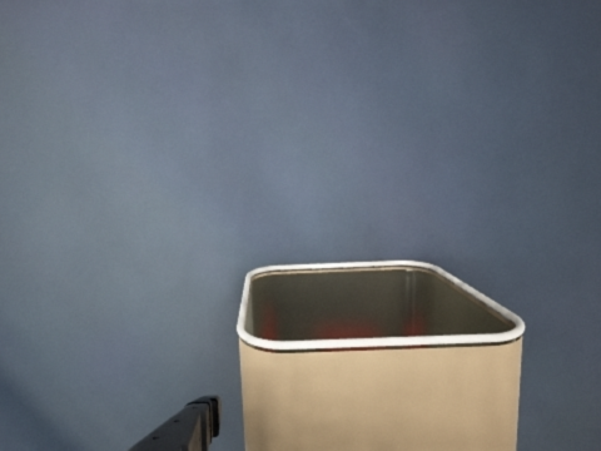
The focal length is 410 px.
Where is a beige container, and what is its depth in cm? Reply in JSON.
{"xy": [426, 353], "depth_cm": 9.7}
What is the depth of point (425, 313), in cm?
16.5
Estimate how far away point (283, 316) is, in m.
0.172
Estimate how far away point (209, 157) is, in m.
0.164
